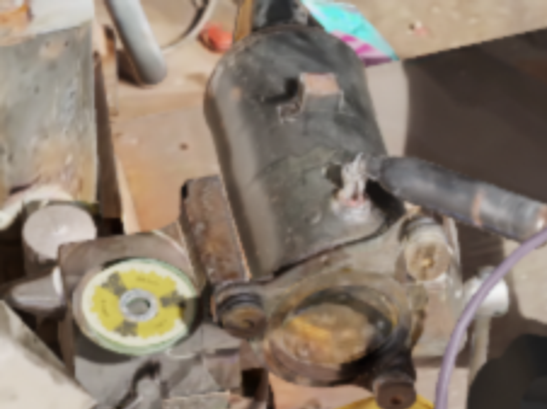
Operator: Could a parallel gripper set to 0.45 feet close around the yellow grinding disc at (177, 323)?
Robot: yes
